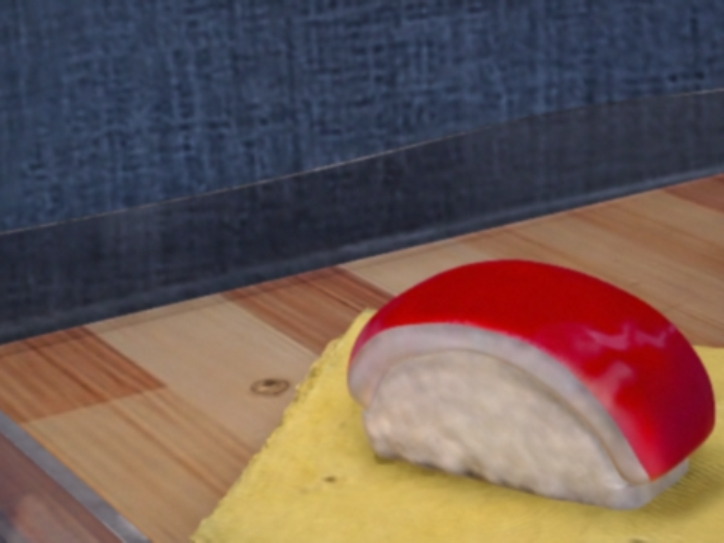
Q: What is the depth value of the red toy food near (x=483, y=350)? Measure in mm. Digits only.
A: 310
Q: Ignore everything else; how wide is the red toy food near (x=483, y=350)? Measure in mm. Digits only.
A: 37
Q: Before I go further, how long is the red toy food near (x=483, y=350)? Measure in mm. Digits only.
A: 59
